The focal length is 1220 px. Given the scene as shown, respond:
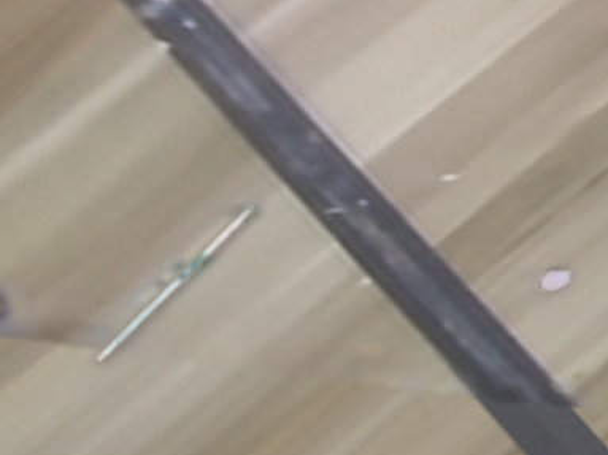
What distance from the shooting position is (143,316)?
919mm

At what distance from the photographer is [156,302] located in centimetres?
92.1

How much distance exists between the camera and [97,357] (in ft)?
2.994

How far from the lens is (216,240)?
3.058 ft

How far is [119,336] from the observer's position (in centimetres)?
91.5
